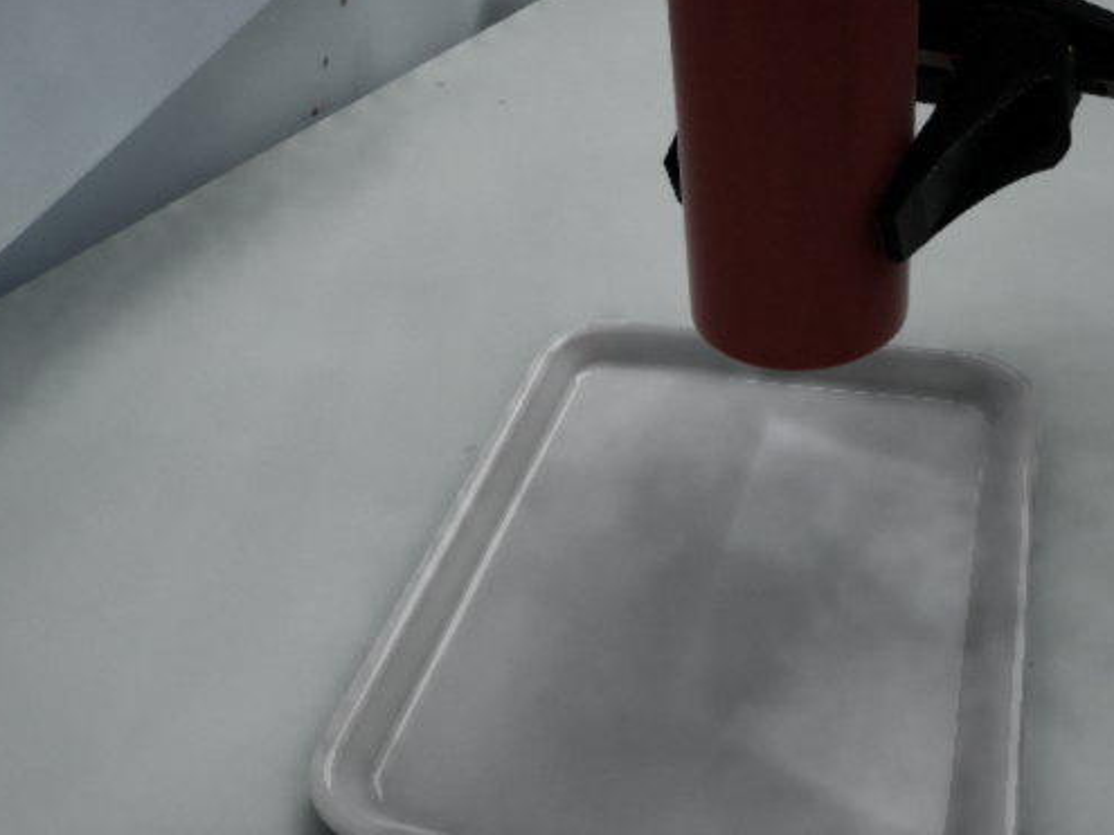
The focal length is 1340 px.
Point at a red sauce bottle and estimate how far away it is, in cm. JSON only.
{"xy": [811, 19], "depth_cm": 34.6}
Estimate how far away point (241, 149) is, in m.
0.764
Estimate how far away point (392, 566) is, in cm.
46.9
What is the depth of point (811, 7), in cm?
34.4
